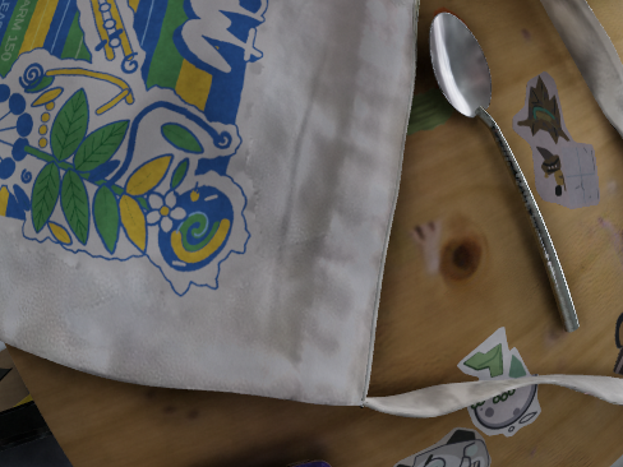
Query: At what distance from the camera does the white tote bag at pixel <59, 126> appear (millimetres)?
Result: 145 mm
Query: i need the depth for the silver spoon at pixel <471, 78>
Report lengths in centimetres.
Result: 17.5 cm
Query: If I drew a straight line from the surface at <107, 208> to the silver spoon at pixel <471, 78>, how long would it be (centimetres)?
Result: 16.7 cm
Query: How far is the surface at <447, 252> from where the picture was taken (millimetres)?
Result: 174 mm
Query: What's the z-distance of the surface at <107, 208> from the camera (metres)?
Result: 0.146 m
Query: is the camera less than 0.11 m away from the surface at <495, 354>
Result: no
